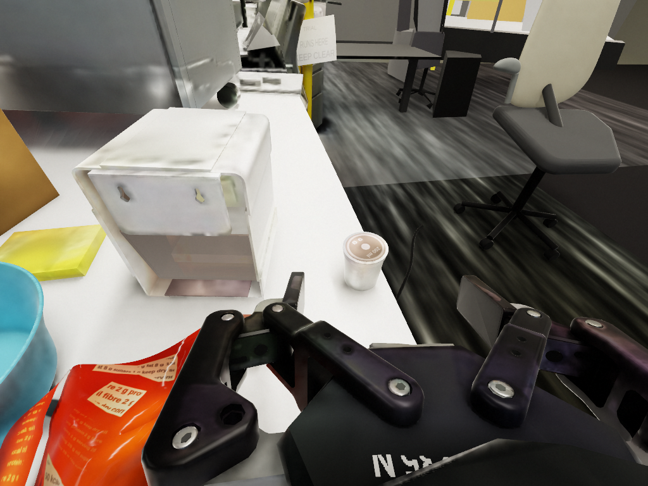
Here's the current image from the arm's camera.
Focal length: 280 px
* **shift to point the fingers at point (238,216):** 5 inches left; 0 inches up
* **closer to fingertips, point (151,124) vs the small lidded cup:** the small lidded cup
* **forward fingertip travel left to point (238,216):** 6 inches
* **the white box near (150,195) offset above or below gripper aim (wrist camera):** 2 inches up
* **point (267,392) alignment move from the gripper's centerline:** 3 inches left; 4 inches down
* **the white box near (150,195) lateral side relative to the gripper:** left
